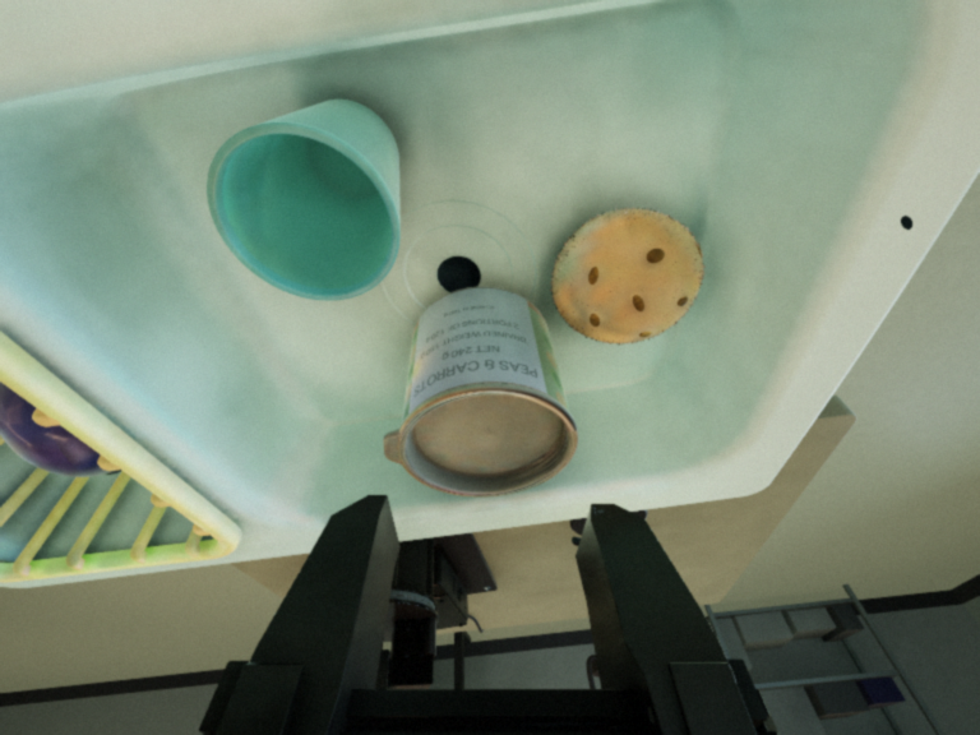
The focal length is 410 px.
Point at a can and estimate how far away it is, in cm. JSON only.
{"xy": [512, 341], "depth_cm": 14.6}
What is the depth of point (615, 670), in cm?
8.2
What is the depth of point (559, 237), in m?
0.160
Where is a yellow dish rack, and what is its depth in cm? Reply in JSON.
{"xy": [64, 402], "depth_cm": 11.7}
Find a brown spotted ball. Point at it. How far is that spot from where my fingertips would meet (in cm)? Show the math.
Where the fingertips would meet: pixel (487, 521), depth ≈ 10.9 cm
Brown spotted ball: pixel (627, 303), depth ≈ 14.2 cm
Ahead = object depth − fingertip depth = 14.2 − 10.9 = 3.3 cm
Right of the fingertips ≈ 4.8 cm
Down from the fingertips ≈ -6.3 cm
Distance = √(ahead² + right² + down²) = √(3.3² + 4.8² + (-6.3)²) = 8.6 cm
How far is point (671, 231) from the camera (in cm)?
13.5
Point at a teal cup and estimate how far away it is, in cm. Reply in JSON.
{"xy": [291, 229], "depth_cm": 11.8}
